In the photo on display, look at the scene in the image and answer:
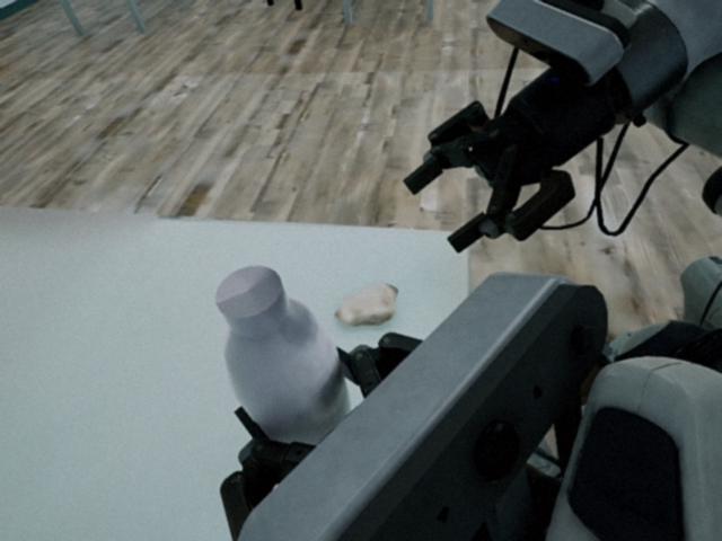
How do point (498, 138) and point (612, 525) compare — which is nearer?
point (612, 525)

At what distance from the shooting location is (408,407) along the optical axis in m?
0.105

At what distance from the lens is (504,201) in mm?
342

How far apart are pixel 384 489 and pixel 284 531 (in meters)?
0.024

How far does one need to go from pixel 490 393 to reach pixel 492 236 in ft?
0.880

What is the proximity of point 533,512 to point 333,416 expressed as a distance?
14.0cm

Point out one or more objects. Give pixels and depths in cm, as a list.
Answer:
- white paper scrap (357,313): 42.3 cm

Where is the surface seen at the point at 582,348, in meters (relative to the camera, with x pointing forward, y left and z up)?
(0.114, -0.062, -0.022)

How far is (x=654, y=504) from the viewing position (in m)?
0.093

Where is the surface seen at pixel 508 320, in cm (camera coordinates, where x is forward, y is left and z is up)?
(11.6, -4.2, -1.4)

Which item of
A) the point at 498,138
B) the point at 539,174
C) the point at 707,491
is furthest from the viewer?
the point at 498,138

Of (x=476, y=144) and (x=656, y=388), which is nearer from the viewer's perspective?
(x=656, y=388)

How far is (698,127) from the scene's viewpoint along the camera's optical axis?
0.364 m

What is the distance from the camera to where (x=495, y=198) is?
0.343 m

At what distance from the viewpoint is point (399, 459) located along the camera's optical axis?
0.308ft

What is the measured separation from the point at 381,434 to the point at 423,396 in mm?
14

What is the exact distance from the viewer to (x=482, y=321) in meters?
0.121

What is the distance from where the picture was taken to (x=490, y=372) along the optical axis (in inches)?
4.09
